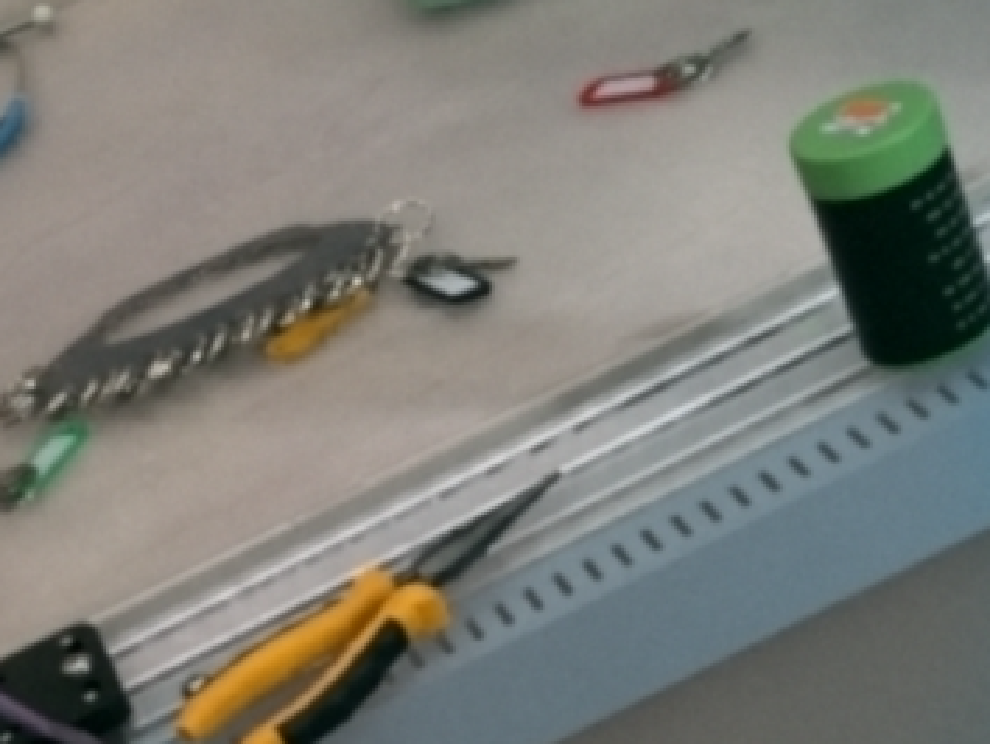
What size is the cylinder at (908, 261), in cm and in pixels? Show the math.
Physical size ≈ 9.6 cm
Edge pixels: (852, 92), (942, 363)
Size in the image = √((942 - 852)² + (363 - 92)²) = 286 px
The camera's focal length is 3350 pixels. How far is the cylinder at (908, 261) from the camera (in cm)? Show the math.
Depth = focal length × physical size / size in the image = 3350 × 9.6 / 286 = 112.4 cm
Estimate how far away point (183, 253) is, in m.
1.507
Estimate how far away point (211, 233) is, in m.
1.512
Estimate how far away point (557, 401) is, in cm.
125.2
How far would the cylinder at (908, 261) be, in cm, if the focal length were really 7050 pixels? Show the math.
Depth = focal length × physical size / size in the image = 7050 × 9.6 / 286 = 236.6 cm
